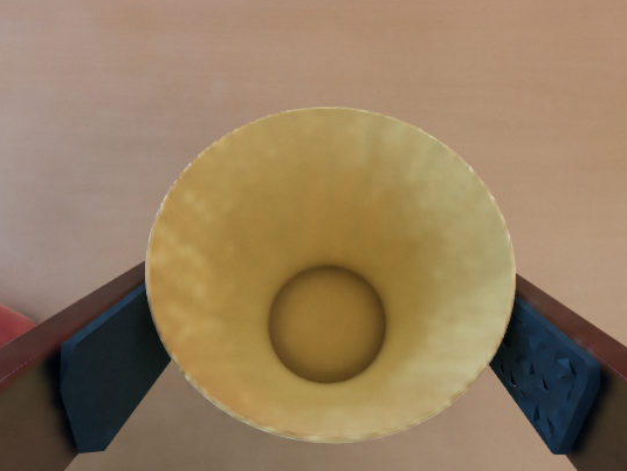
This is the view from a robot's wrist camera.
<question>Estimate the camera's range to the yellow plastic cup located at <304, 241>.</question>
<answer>12.9 cm.</answer>
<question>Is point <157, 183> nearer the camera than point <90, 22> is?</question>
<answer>Yes.</answer>
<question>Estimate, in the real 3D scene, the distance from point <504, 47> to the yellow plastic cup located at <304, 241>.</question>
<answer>31.5 cm.</answer>
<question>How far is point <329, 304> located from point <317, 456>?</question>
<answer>7.6 cm.</answer>
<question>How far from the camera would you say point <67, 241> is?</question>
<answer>20.9 cm.</answer>
